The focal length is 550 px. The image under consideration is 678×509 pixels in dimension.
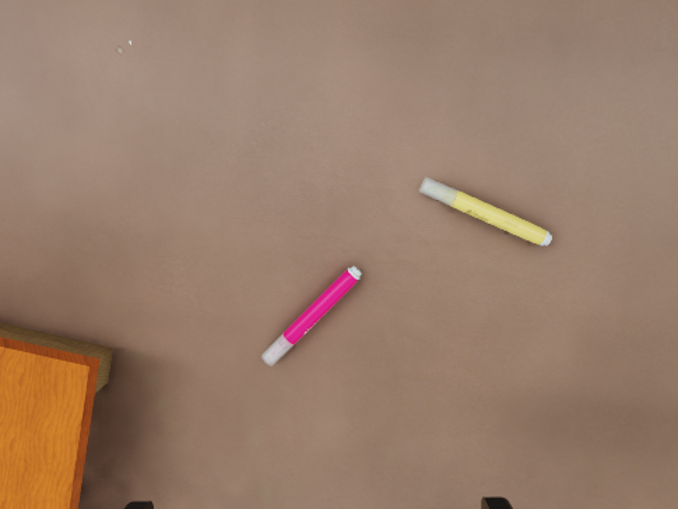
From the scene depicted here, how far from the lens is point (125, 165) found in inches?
21.50

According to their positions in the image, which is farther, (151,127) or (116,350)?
(116,350)

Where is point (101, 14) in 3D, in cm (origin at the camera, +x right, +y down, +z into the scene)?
(-23.0, -23.2, 52.5)

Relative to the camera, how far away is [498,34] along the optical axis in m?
0.52

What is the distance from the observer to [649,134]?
1.737ft

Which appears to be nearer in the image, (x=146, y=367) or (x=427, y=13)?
(x=427, y=13)

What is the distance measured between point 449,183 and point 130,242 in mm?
328

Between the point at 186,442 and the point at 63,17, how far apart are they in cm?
45.2

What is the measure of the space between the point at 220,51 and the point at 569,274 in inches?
16.00

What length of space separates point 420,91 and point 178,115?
237mm

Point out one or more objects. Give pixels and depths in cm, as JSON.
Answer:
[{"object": "yellow pen", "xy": [531, 231], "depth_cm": 52.9}, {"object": "pink pen", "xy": [334, 288], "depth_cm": 54.4}]

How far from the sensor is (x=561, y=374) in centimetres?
56.7

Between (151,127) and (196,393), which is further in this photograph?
(196,393)

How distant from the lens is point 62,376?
47.6 centimetres

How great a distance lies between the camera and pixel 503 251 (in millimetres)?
549

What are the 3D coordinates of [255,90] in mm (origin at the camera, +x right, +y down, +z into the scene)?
(-82, -159, 532)

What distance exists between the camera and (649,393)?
56.8 centimetres

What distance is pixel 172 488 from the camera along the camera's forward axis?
599mm
